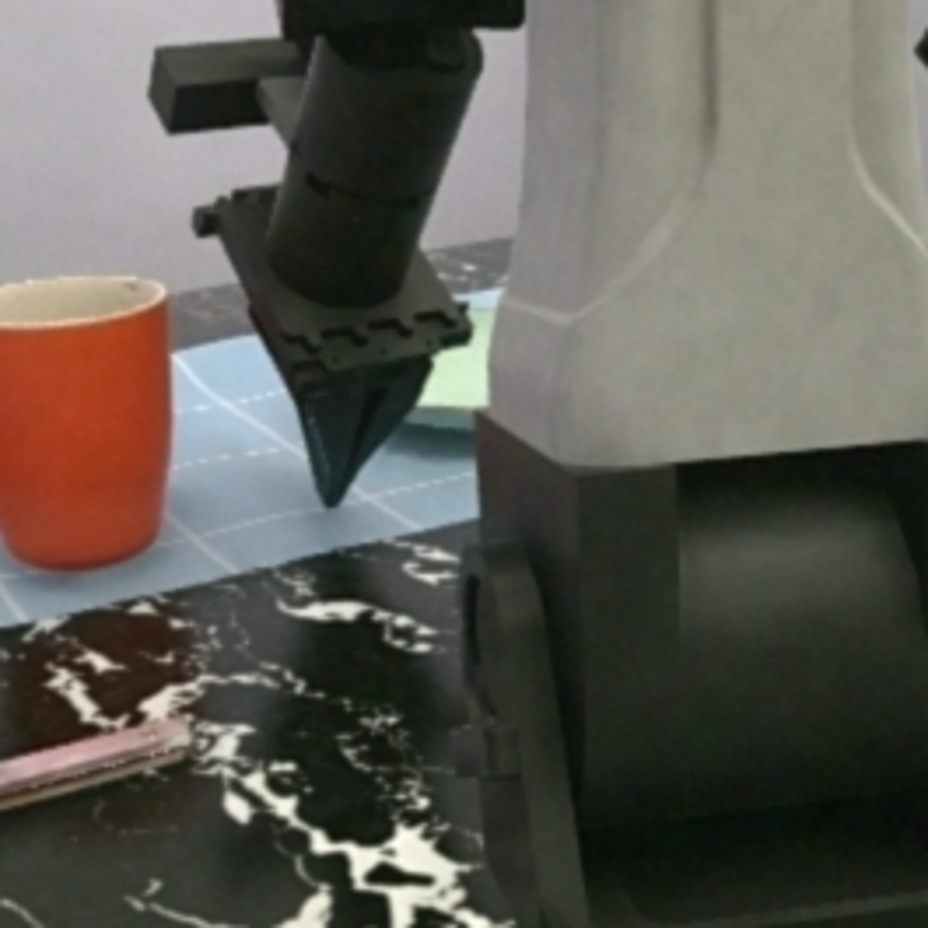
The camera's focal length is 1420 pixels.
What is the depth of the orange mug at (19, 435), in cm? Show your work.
True span ≈ 11.4 cm
Edge pixels: (19, 283), (19, 562)
Span in the image = 562 - 283 = 279 px
Distance from the camera = focal length * true span / span in the image = 1420 * 11.4 / 279 = 58.0 cm
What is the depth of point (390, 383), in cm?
54.8
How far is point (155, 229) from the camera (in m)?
1.046
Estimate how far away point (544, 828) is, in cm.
21.6
